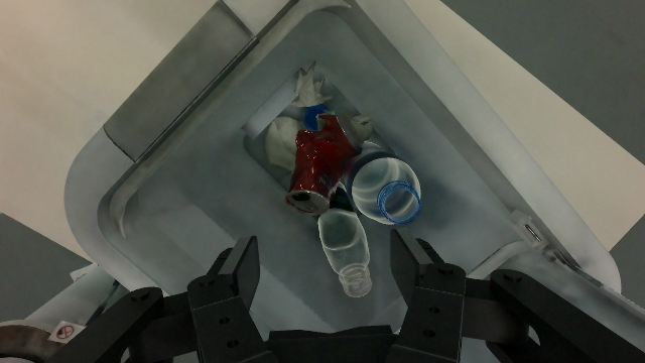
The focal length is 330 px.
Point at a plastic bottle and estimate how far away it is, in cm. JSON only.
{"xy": [387, 176], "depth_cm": 30.0}
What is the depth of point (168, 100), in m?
0.142
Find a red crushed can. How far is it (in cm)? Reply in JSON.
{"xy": [313, 174], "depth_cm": 38.2}
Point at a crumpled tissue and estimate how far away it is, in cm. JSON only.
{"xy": [302, 82], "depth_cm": 36.4}
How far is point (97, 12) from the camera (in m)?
0.439
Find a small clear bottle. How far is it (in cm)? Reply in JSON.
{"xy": [336, 239], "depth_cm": 37.2}
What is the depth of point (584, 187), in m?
0.513
